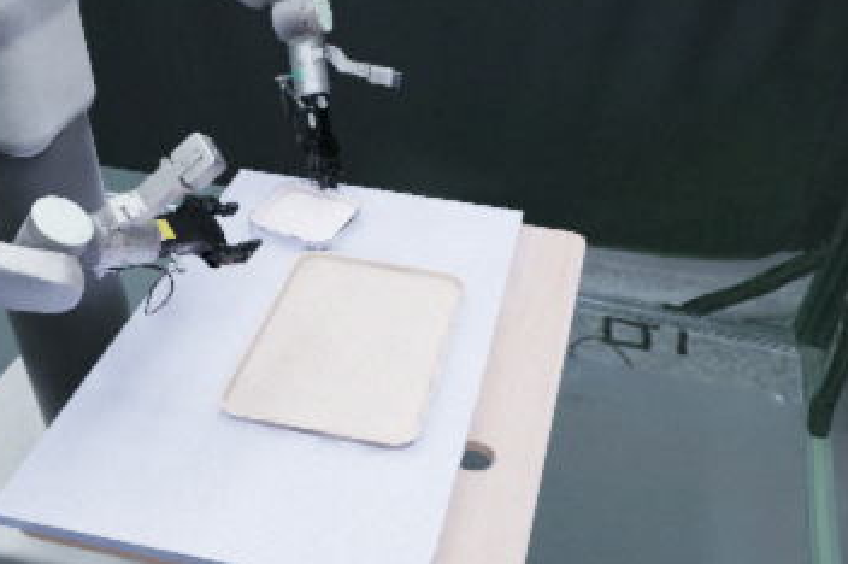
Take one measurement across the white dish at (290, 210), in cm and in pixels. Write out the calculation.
Actual size ≈ 14.7 cm
Opposite edges: (262, 201), (346, 225)
Size in the image = √((346 - 262)² + (225 - 201)²) = 87 px
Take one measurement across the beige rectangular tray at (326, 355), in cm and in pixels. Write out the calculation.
Actual size ≈ 26.1 cm
Opposite edges: (255, 329), (440, 366)
Size in the image = √((440 - 255)² + (366 - 329)²) = 189 px
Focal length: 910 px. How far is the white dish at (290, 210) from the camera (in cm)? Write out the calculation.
Depth = focal length · actual size / size in the image = 910 · 14.7 / 87 = 153.8 cm
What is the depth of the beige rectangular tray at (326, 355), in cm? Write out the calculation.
Depth = focal length · actual size / size in the image = 910 · 26.1 / 189 = 125.7 cm
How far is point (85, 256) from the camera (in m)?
0.940
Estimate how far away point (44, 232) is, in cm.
86.8
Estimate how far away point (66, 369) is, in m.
1.336
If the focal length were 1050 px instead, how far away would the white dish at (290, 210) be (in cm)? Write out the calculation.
Depth = focal length · actual size / size in the image = 1050 · 14.7 / 87 = 177.4 cm
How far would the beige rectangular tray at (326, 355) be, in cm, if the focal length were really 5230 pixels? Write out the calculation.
Depth = focal length · actual size / size in the image = 5230 · 26.1 / 189 = 722.2 cm
